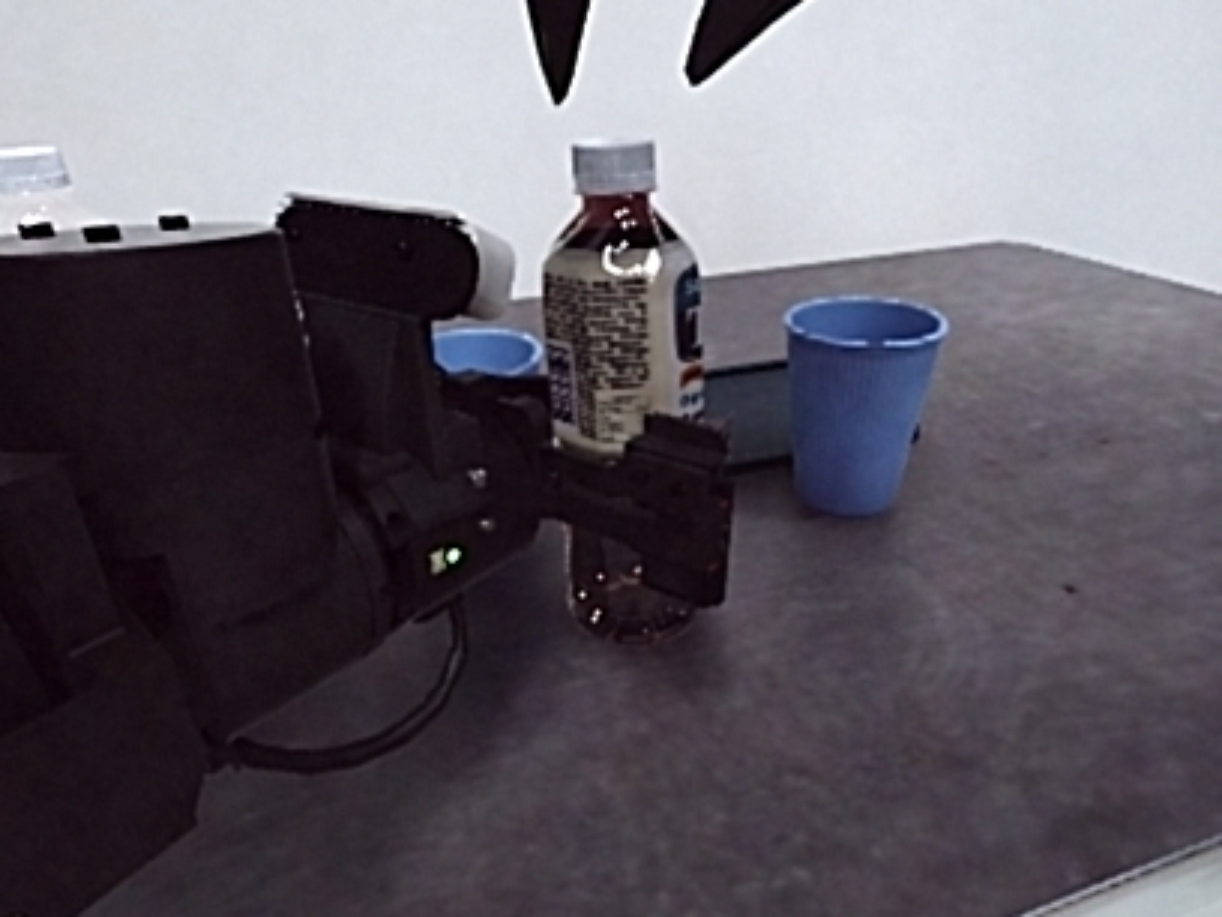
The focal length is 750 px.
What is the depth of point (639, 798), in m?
0.27
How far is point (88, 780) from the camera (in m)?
0.12
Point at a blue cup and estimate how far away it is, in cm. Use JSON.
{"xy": [867, 379], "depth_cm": 37.6}
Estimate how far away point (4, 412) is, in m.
0.13
